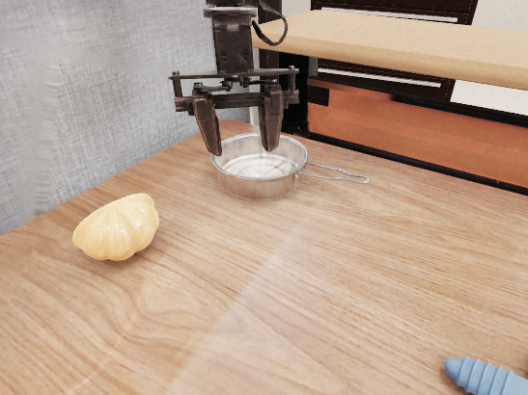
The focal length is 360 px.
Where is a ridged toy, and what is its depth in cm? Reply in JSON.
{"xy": [125, 214], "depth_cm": 26.0}
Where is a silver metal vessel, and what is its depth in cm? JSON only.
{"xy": [257, 175], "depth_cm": 38.7}
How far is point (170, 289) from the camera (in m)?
0.26
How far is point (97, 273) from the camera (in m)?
0.27
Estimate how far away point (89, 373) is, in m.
0.21
